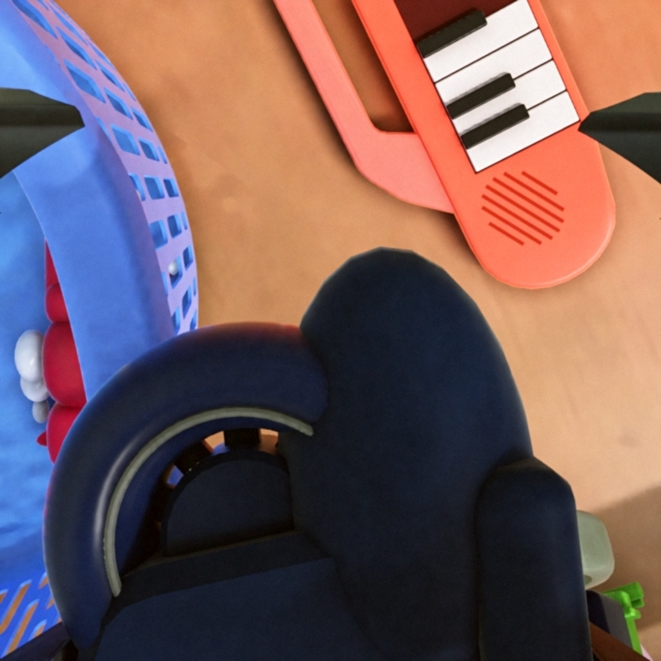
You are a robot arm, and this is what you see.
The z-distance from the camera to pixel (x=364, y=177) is 0.411 m.
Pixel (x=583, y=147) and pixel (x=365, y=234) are 0.115 m apart.
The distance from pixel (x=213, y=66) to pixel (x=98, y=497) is 0.339 m.
